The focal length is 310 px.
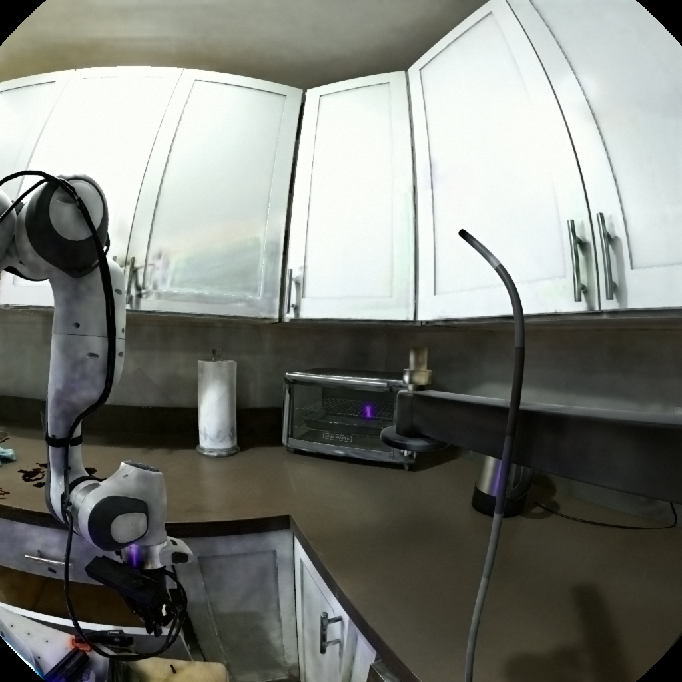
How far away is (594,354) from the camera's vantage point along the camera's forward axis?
0.596 metres

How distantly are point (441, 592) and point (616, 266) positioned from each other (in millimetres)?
555

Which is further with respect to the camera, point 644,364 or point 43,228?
point 644,364

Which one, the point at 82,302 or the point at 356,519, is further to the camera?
the point at 356,519

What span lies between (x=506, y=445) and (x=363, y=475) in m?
0.804

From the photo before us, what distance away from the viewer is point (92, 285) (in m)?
0.288

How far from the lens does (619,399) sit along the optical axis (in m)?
0.521

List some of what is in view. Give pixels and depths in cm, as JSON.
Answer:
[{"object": "corner cabinet door", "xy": [342, 190], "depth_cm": 85.2}, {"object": "white paper towel roll", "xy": [219, 409], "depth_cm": 88.6}, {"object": "cabinet doors", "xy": [224, 243], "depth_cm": 82.8}, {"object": "silver electric kettle", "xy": [483, 503], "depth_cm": 58.2}]

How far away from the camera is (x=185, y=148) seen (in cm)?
75.4

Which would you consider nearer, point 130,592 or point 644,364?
point 130,592

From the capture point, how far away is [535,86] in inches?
15.30

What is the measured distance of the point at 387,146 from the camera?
0.804 metres

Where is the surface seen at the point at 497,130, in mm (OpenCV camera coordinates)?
(342, -459, 507)

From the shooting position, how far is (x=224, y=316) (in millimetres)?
848

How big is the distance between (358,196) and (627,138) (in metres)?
0.705

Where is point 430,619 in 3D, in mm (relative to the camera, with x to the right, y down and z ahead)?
(123, 383, 294)

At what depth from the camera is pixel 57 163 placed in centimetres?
56.2

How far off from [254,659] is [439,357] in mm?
1239
